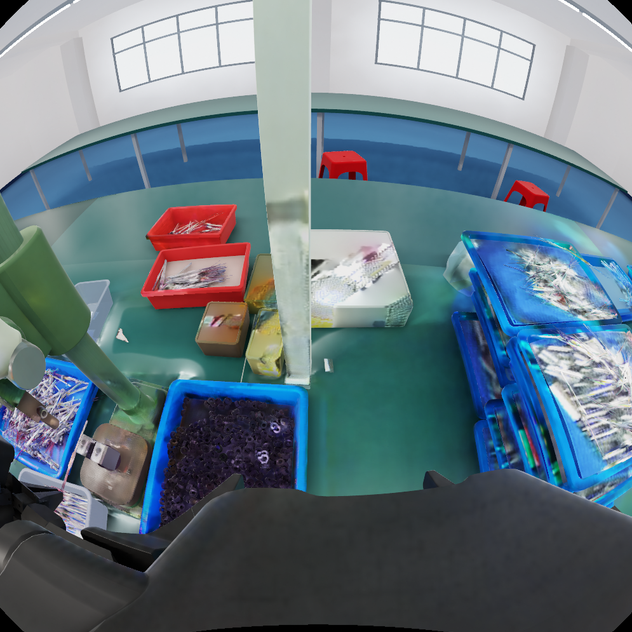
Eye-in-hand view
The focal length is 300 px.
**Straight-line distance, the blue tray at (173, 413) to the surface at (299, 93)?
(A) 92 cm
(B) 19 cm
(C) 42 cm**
C

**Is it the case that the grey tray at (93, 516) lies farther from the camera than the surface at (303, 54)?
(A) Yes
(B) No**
A

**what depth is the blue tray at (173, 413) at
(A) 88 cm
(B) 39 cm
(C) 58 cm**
B

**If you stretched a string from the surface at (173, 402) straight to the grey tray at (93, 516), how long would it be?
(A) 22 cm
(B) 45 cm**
A

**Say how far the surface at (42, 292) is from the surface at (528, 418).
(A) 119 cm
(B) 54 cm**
B

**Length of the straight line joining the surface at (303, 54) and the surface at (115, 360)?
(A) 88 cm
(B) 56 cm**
B

